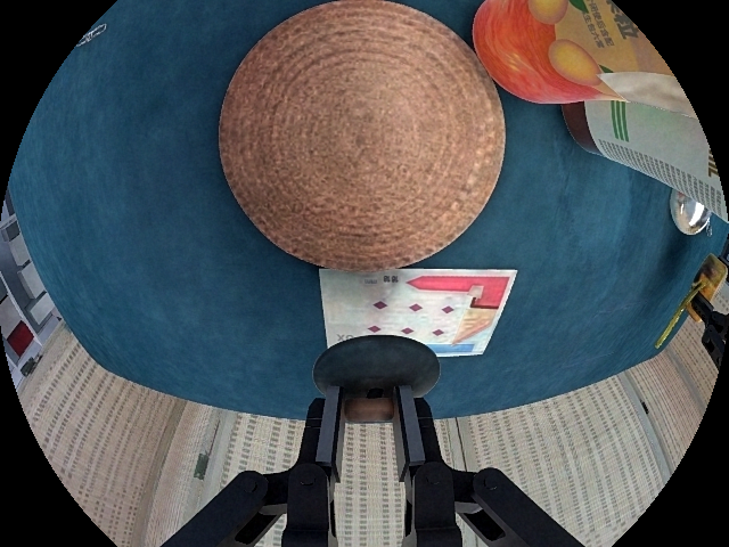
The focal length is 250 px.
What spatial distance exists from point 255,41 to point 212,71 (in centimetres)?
2.9

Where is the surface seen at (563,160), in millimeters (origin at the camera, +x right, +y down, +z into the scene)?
(128, -73, 116)

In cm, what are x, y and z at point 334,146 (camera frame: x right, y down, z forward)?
(-1.5, -6.3, 11.4)

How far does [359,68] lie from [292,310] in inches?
6.38

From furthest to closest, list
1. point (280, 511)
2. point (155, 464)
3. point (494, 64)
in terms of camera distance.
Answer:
1. point (155, 464)
2. point (494, 64)
3. point (280, 511)

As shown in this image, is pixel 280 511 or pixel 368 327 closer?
pixel 280 511

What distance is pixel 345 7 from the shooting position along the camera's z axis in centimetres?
7.2

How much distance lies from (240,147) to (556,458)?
27.47 inches

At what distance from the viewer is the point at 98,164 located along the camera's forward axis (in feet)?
0.347

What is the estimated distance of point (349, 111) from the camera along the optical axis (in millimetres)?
104

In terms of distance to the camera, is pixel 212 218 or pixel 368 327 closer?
pixel 212 218

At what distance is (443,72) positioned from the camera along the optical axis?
9.1 centimetres

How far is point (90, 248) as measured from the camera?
146 millimetres

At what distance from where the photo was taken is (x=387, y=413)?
0.313 feet

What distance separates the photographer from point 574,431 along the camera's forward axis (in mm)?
347

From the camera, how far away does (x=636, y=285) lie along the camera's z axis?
176 mm

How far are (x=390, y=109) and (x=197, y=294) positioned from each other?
0.625 ft

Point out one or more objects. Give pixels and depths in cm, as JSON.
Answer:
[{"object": "round dark grey lid", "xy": [340, 365], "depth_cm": 10.0}, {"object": "round woven coaster", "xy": [344, 174], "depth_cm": 12.2}]
